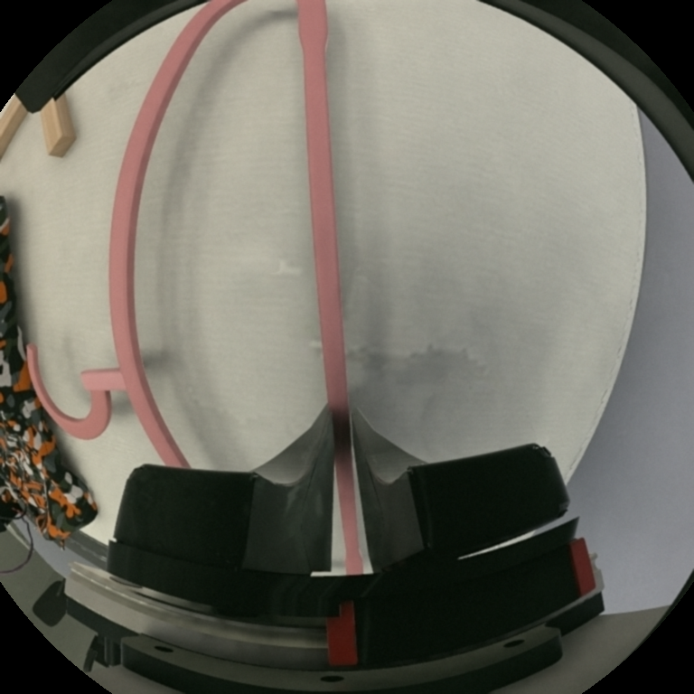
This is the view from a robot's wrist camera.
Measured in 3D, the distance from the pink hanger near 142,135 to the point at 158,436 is 5.9 in.
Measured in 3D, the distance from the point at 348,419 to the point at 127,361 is 4.4 in.
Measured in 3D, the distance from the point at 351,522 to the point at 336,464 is 2.0 in.
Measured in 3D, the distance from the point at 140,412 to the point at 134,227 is 3.7 in.
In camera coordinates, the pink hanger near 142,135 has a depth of 3.2 in.
